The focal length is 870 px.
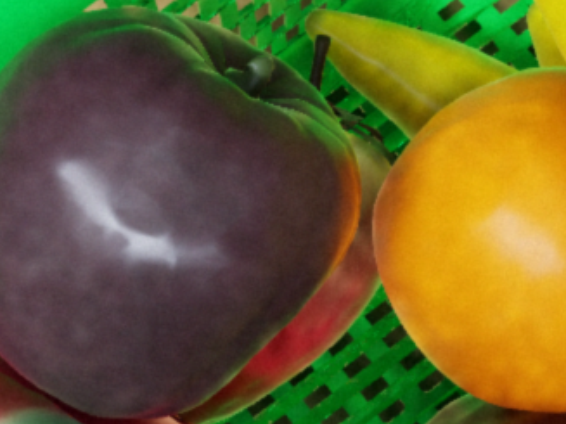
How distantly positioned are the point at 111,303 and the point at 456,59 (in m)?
0.106

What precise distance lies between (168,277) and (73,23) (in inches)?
1.48

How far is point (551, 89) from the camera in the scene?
0.144 meters

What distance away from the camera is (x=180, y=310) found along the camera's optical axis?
110mm

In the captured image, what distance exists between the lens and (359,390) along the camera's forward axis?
0.688 ft

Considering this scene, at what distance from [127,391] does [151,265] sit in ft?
0.068

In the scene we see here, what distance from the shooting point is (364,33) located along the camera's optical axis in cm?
18.6

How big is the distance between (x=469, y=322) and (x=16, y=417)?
7.2 cm

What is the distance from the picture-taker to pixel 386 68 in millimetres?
186

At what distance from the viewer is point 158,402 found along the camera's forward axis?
4.69 inches

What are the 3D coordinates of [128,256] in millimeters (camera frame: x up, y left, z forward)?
(-6, 19, 106)

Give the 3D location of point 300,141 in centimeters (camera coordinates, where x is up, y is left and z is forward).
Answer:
(0.9, -0.2, 11.5)

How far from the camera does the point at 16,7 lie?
11.8 cm

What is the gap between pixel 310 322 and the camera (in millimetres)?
170

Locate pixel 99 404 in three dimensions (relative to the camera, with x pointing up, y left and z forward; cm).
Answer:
(-2.7, 2.5, 11.8)

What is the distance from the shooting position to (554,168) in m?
0.134
